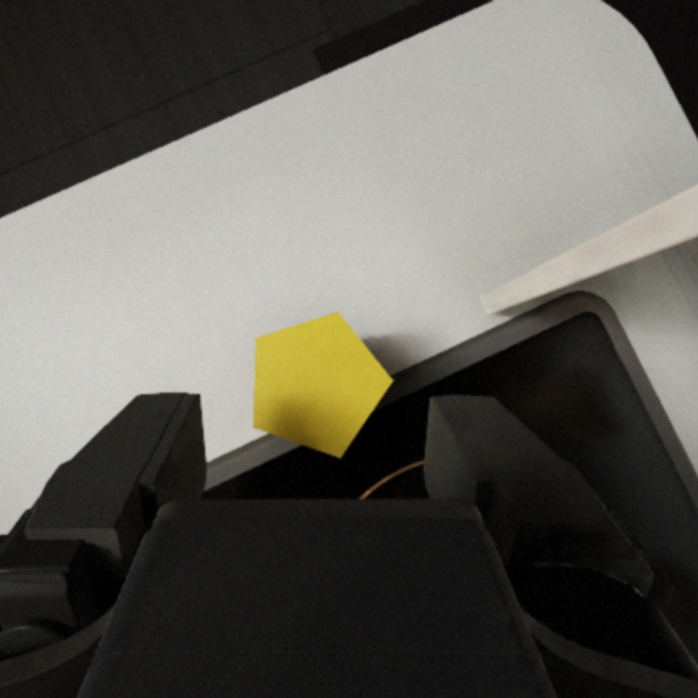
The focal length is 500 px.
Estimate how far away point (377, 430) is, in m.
0.173
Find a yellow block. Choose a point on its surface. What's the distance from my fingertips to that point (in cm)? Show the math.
Where the fingertips would meet: at (316, 430), depth ~ 11.3 cm
Yellow block: at (315, 364), depth ~ 13.7 cm
Ahead = object depth - fingertip depth = 13.7 - 11.3 = 2.4 cm
Right of the fingertips ~ 0.0 cm
Down from the fingertips ~ -1.4 cm
Total distance = sqrt(ahead**2 + right**2 + down**2) = sqrt(2.4**2 + 0.0**2 + (-1.4)**2) = 2.8 cm
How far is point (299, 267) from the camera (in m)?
0.180
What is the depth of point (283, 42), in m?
0.765
